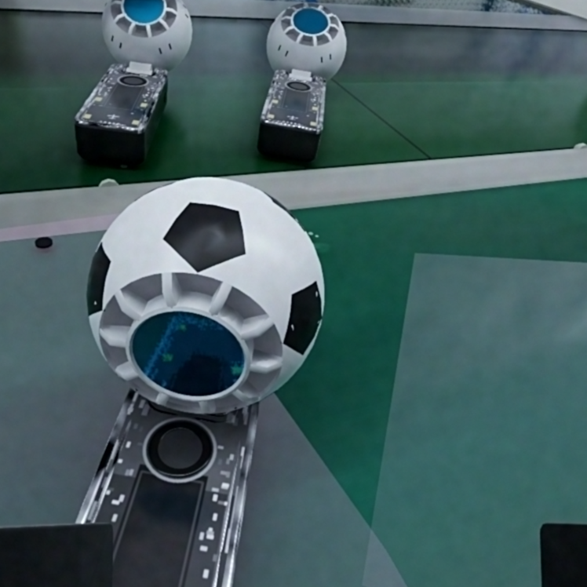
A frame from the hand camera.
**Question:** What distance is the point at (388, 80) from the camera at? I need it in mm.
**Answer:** Approximately 530 millimeters.

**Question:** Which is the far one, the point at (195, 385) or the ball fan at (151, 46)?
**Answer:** The ball fan at (151, 46).

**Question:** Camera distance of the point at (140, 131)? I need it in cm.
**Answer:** Approximately 30.7 centimeters.

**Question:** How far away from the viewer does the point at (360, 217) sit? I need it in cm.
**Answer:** Approximately 32.1 centimeters.

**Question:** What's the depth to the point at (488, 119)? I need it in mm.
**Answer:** Approximately 488 millimeters.

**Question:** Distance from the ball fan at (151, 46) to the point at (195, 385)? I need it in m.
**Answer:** Approximately 0.312 meters.

